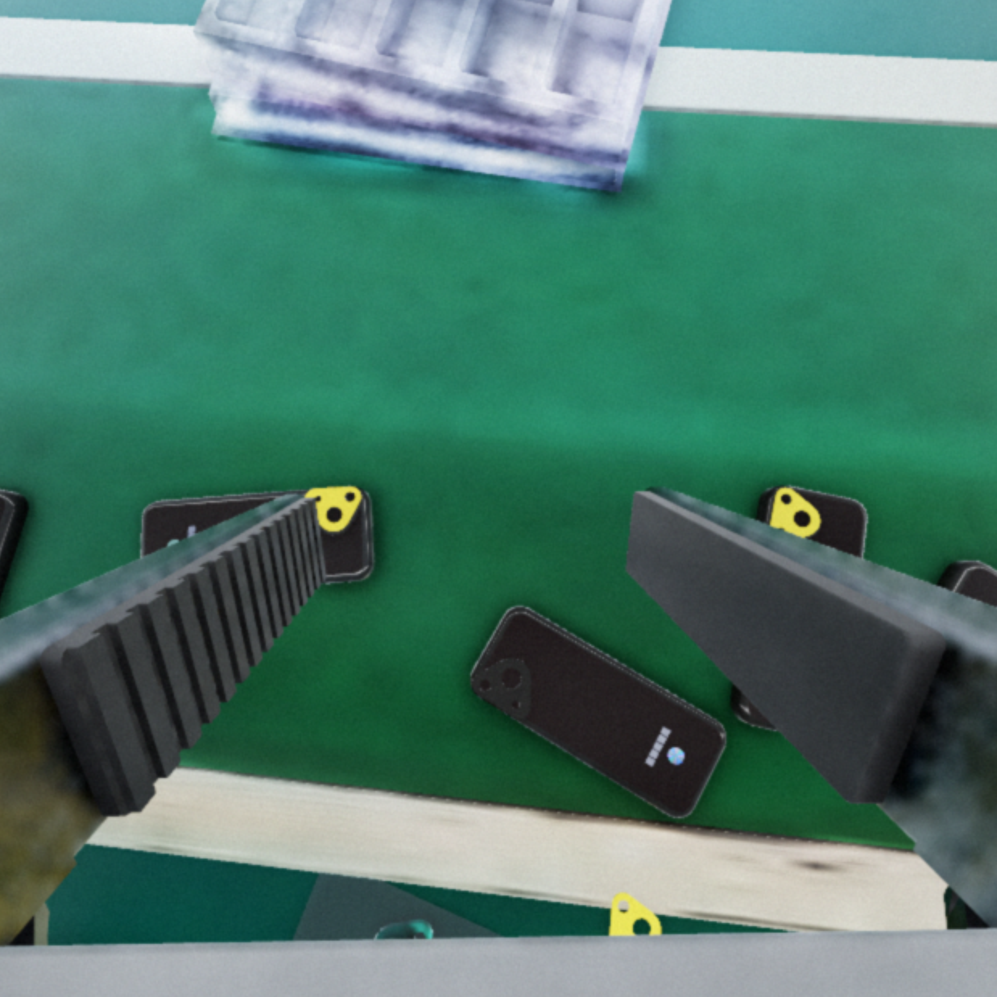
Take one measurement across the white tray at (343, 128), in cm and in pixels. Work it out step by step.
True span ≈ 23.0 cm
Edges: (214, 107), (621, 188)
Apparent span = √((621 - 214)² + (188 - 107)²) = 415 px
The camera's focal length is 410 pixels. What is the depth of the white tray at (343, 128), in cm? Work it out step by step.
Depth = focal length × true span / apparent span = 410 × 23.0 / 415 = 22.7 cm
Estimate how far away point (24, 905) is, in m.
0.035
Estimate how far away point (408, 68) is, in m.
0.201
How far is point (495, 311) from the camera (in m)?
0.221
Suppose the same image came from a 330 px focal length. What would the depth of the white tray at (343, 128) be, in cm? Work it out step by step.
Depth = focal length × true span / apparent span = 330 × 23.0 / 415 = 18.3 cm
